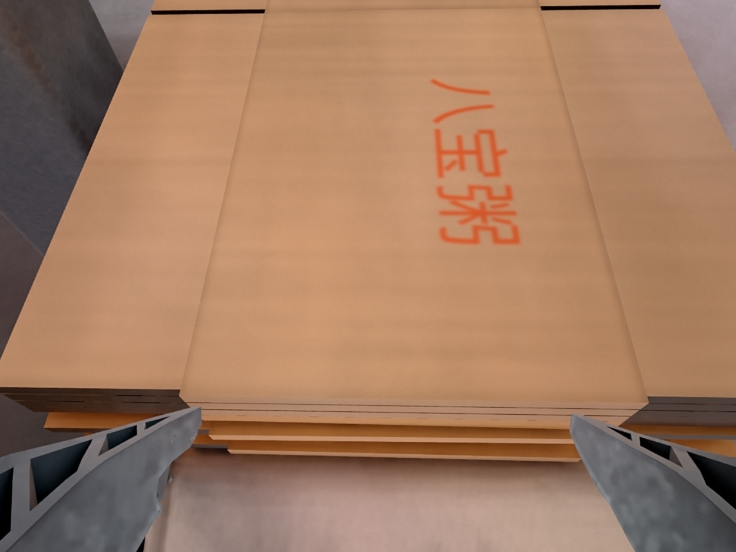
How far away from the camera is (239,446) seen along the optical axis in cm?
21.1

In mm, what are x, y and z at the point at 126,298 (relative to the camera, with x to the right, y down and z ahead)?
(-83, 8, 179)

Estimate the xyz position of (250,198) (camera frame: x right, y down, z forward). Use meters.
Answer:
(-0.046, -0.030, 0.202)

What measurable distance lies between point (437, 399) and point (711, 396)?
0.082 meters

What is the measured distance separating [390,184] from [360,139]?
2.8 cm

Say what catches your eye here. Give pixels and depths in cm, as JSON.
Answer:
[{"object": "brown cardboard box", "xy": [504, 412], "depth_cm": 16.6}]

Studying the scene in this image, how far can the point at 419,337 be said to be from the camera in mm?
168

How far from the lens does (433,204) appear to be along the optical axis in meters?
0.198

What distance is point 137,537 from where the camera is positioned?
89 mm

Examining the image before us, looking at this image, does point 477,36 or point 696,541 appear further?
point 477,36

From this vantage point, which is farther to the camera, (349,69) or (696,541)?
(349,69)

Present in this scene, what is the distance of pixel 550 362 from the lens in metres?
0.163

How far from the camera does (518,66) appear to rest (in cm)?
24.1

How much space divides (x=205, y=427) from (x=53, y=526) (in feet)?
0.402

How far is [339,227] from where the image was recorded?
7.60 inches

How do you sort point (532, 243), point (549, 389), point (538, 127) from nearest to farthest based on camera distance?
point (549, 389)
point (532, 243)
point (538, 127)

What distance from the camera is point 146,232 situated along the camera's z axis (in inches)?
7.63

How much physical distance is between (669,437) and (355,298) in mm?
123
